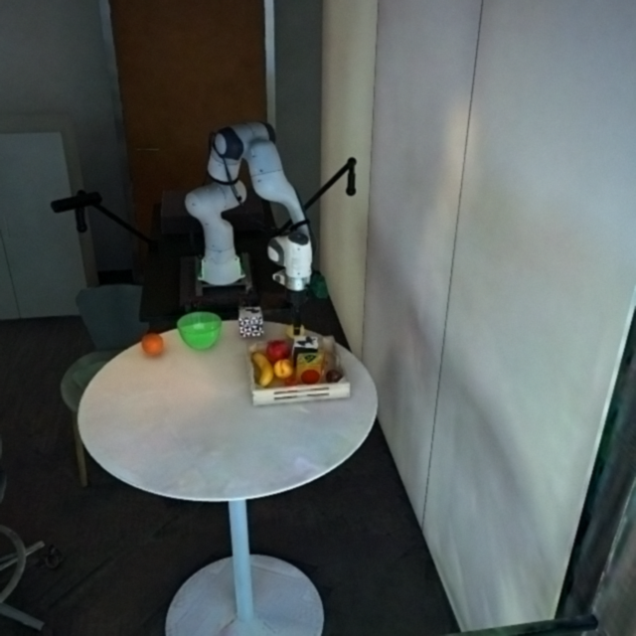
Taking depth into account, what's the distance between the green bowl at (199, 331) and the chair at (17, 615)? Round it.
1.2 metres

What depth would a depth sensor at the camera report for the printed cube at (248, 316)? Round it.
2.5 metres

Which one's further back, the toy cube at (306, 372) or the chair at (17, 615)?
The chair

